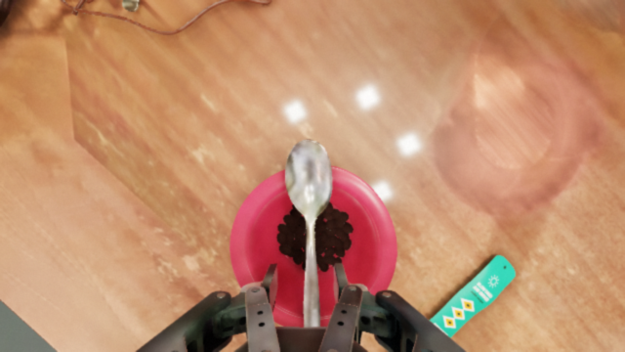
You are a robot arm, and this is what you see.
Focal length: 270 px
Operator: What lateral correction lines the TCP up with the green packet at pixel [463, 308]?
Options: left: 16.4 centimetres | right: 16.4 centimetres
Robot: right: 16.4 centimetres
Operator: Am I closer to the silver spoon at pixel [315, 166] or to the point at [453, 11]?
Options: the silver spoon at pixel [315, 166] | the point at [453, 11]
Robot: the silver spoon at pixel [315, 166]
Operator: The green packet: how far in front of the fingers, along the direction the hand points?
Options: 1.8 centimetres | 14.0 centimetres | 7.1 centimetres | 3.6 centimetres
Robot: 7.1 centimetres
Operator: How far forward is the point at [234, 94], measured from the fingertips along where the gripper points?
Options: 8.6 centimetres | 1.0 centimetres | 2.0 centimetres | 4.2 centimetres
Robot: 8.6 centimetres
Operator: In end-effector terms, how much left/right and up/down until the tool tip points at the point at [234, 94]?
Options: right: 7.5 centimetres / up: 15.2 centimetres | left: 7.5 centimetres / up: 15.2 centimetres | left: 7.5 centimetres / down: 15.2 centimetres | right: 7.5 centimetres / down: 15.2 centimetres
Robot: left: 7.5 centimetres / up: 15.2 centimetres
Operator: Should the jaws be shifted right to match up with the point at [32, 137]?
Options: Yes | No
Robot: No
Operator: Find the gripper-frame vertical offset from the pointing axis to the green packet.
Options: down: 7.1 centimetres | up: 7.1 centimetres
Robot: down: 7.1 centimetres
Operator: On the wrist camera, does the arm need to shift up or down to be pointed dead at the point at [32, 137]?
Options: down | up
Robot: up
